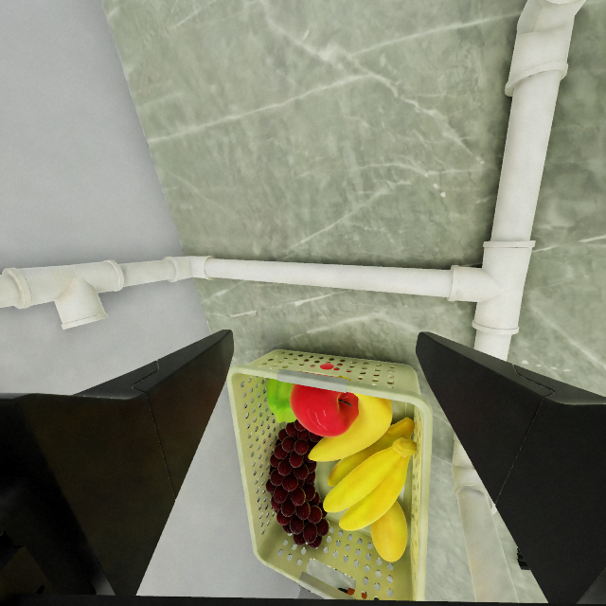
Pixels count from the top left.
Operator: I'm trying to aim at the yellow bananas at pixel 357,488 — tell me the sideways and up/down shift. I need it in inches. A rough figure will do. Digits only. Use signs: + is left and down.
Robot: [-2, 9]
Operator: To get the tool pointing straight at the surface at 297,86, which way do I go and by how much in inches? A rough figure will do. Digits only. Count left and down as positive.
Robot: [1, -7]
Operator: Sideways distance, fingertips to the surface at 496,57 in inches? A rough figure will do. Digits only. Count left as positive.
Robot: -6
Operator: how much distance between gripper fingers and the surface at 530,293
I need it in inches. A rough figure will do. Digits only.
Robot: 9
